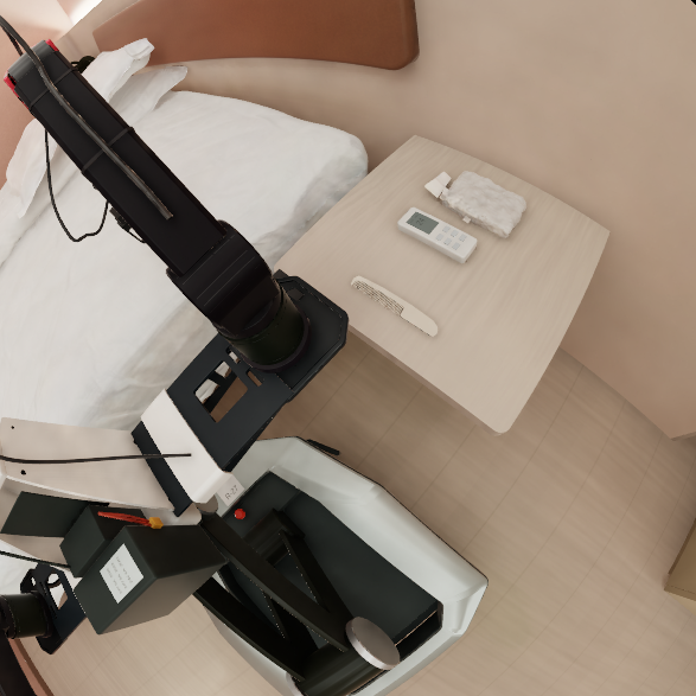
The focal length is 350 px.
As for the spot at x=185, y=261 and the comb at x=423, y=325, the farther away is the comb at x=423, y=325.
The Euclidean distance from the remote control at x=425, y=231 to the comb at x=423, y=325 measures 16.9cm.
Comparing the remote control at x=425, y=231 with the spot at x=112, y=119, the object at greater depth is the remote control at x=425, y=231.
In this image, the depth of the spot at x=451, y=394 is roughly 47.1cm.
